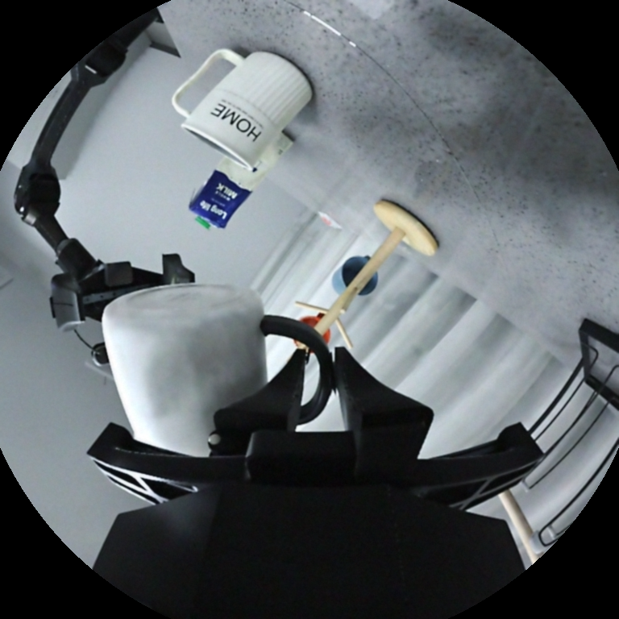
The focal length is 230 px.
> Give the two-axis move, ignoring depth, that centers the gripper on the wooden mug tree near [395, 222]. Measure in cm.
right 12.2; up 8.3
> The cream white mug near [283, 91], relative to the gripper: left side or right side?
left
> If the end effector travels 11 centimeters straight along where it's pointed, does it stop short of the wooden mug tree near [395, 222]? (Y/N)
Y.
> Looking through the gripper camera, what's the vertical distance between the gripper's aim line and the cream white mug near [283, 91], in cm?
up 19.2
> Ignoring left-right and up-down, how far ahead of the fingers along the tool axis is the cream white mug near [283, 91], in cm? Leave out the unit.
7.2
